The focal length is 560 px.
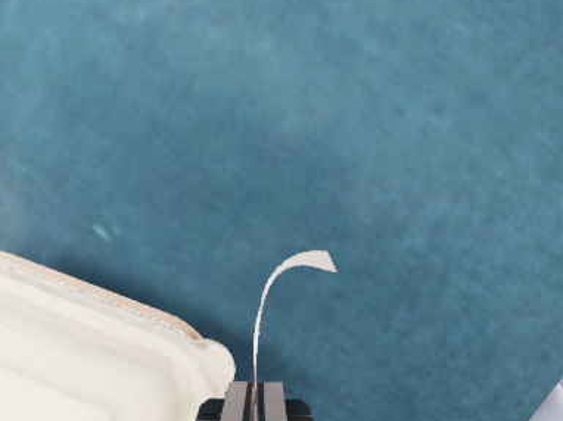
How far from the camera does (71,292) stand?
0.186 m

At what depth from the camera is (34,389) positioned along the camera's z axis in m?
0.185

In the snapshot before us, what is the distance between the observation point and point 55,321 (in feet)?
0.620

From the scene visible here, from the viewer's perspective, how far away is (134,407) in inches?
7.34

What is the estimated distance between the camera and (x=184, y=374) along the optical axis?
0.188 metres

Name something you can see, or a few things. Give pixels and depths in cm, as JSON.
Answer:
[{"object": "pink paper strip", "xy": [323, 259], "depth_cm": 14.0}, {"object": "cream container", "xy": [44, 270], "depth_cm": 19.6}]

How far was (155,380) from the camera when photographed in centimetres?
18.7

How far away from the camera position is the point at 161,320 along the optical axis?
192 millimetres
